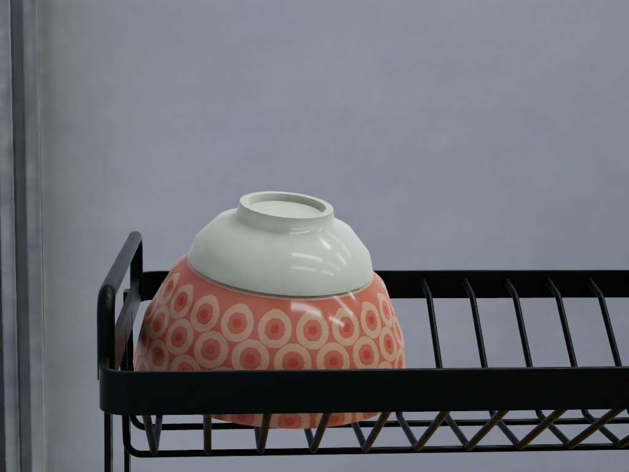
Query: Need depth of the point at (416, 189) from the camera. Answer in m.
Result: 0.950m
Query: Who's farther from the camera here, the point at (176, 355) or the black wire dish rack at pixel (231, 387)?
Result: the point at (176, 355)
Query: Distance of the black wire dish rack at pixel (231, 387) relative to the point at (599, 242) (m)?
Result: 0.668m
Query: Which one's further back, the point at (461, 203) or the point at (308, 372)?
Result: the point at (461, 203)
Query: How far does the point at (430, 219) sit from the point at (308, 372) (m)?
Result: 0.594m
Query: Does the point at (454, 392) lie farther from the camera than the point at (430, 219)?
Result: no
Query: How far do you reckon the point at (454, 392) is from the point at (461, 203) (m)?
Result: 0.590m
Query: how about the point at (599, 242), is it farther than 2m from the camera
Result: no
